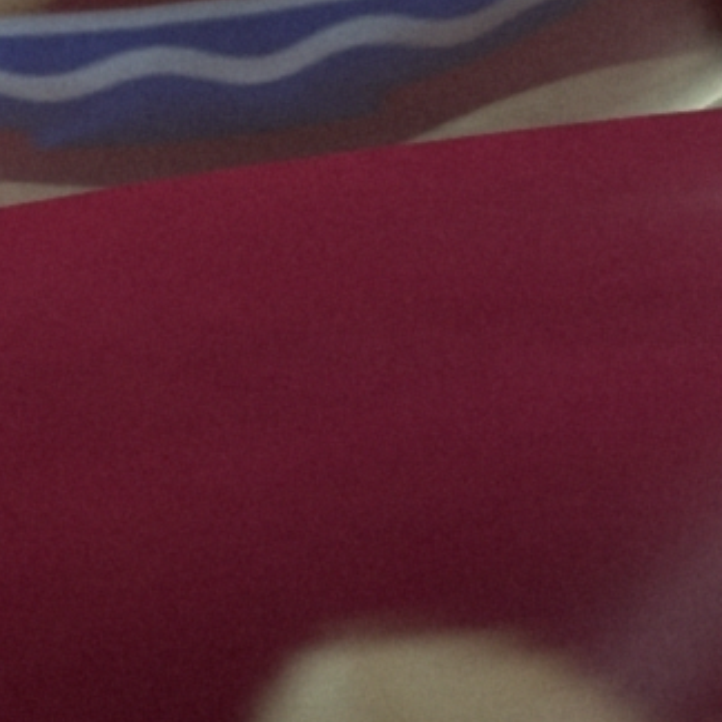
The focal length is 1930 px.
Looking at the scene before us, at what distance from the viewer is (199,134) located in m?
0.117

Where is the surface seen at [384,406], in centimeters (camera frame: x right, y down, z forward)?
(0.1, 0.2, 8.6)

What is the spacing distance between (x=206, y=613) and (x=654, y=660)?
19mm

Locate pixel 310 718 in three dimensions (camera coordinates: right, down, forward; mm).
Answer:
(-2, 15, 81)

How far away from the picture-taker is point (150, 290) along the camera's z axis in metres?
0.089

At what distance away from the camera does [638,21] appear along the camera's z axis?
0.116 metres

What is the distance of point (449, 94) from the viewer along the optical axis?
11.9 centimetres

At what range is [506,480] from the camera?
8.5 centimetres

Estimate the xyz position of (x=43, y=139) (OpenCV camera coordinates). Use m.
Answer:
(-0.019, -0.013, 0.116)

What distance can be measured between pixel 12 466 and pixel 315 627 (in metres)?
0.016

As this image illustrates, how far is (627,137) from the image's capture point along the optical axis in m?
0.089

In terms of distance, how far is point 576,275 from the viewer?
0.289 ft

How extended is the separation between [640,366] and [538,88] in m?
0.039

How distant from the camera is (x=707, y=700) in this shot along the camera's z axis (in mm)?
81

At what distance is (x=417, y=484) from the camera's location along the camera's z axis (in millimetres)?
85
